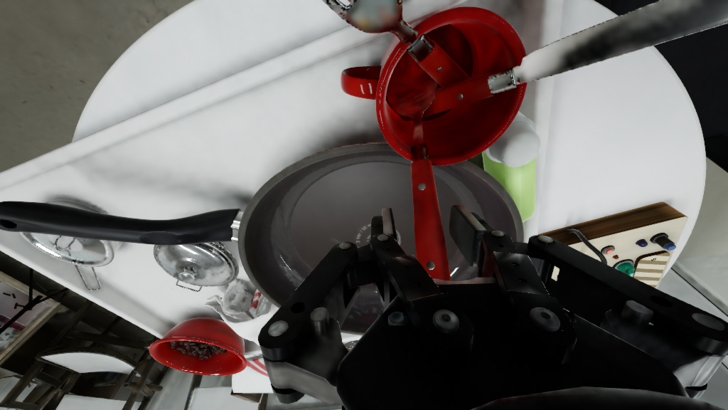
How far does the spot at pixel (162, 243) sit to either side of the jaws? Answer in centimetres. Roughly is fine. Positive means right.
-23
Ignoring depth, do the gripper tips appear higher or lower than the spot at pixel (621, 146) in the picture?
lower
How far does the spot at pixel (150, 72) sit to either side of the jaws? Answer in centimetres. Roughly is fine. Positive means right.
-23
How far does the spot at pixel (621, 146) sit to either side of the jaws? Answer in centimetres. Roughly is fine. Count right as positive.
23
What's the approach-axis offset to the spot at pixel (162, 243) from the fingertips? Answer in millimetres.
58
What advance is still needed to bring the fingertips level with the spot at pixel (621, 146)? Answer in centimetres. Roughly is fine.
12
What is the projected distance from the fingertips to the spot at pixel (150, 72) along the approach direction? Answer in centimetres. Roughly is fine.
10
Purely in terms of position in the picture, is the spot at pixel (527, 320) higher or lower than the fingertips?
lower
